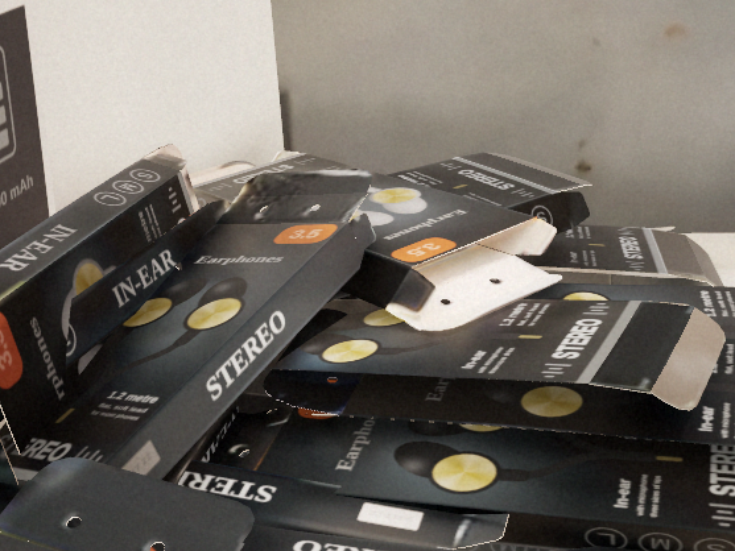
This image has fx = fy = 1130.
### What's the length of the vector from the flat black box seen at 392,274 to the spot at pixel 693,481 (m)? Just the number.
0.143

### which one closer to camera, the flat black box seen at 392,274 or the spot at pixel 148,542?
spot at pixel 148,542

### dist the spot at pixel 148,542 to the spot at pixel 436,181 (m)? Just the number.
0.306

### How far into the scene is the spot at pixel 159,414, counting from the camera (m)? Just the number.
0.366

### Distance of the spot at pixel 436,181 from the lens (m)? Just the number.
0.573

### what is distance of the spot at pixel 693,481 to the camera
[m] Just the number.
0.360

